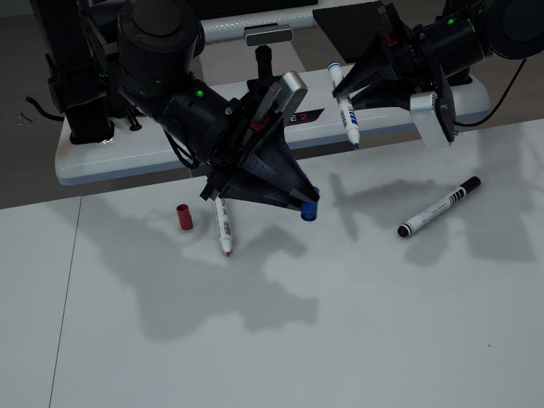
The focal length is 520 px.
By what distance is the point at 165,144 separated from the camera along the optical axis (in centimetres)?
80.7

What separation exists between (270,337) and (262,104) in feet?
0.755

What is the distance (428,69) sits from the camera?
53.6cm

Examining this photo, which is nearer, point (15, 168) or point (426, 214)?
point (426, 214)

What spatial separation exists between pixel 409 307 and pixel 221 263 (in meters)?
0.212

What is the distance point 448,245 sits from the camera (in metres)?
0.593

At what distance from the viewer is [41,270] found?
60.8 cm

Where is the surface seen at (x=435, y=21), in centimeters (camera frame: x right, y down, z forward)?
(25.5, -28.4, 81.2)

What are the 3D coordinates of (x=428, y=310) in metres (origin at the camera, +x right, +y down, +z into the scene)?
(0.157, 0.107, 0.525)

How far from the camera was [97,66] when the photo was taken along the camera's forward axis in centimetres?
73.6

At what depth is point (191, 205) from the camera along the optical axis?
0.682 meters

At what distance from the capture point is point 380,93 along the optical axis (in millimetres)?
588

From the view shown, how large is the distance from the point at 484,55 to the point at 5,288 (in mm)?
576

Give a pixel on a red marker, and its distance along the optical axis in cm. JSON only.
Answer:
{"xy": [221, 211], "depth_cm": 64.4}

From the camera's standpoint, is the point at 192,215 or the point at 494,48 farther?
the point at 192,215

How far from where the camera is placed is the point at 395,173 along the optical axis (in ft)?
2.307

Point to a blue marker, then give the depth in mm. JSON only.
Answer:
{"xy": [347, 119], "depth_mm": 564}

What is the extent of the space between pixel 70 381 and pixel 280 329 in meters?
0.204
